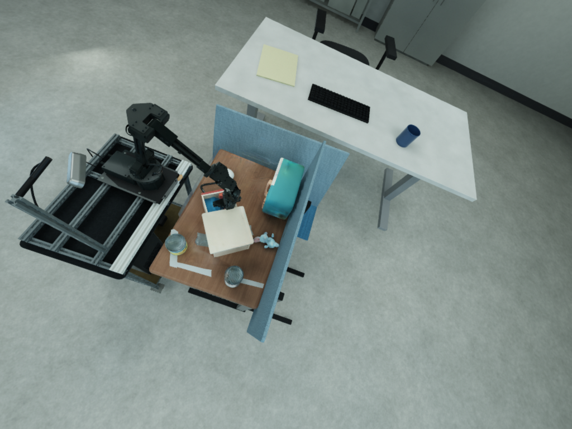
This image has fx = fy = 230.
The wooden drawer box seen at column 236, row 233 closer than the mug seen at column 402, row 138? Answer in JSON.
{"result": true}
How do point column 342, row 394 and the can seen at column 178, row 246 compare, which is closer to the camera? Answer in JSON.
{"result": "can seen at column 178, row 246"}
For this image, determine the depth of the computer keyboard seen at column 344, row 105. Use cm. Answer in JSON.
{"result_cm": 125.6}
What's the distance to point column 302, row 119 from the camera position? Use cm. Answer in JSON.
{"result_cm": 115.6}
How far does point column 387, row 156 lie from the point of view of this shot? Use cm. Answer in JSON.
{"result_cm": 120.0}
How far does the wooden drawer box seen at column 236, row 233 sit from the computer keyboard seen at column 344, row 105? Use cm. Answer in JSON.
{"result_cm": 95.4}
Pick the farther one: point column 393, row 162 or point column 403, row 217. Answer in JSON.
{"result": "point column 403, row 217"}
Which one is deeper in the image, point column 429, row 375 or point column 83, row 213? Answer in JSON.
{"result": "point column 429, row 375"}
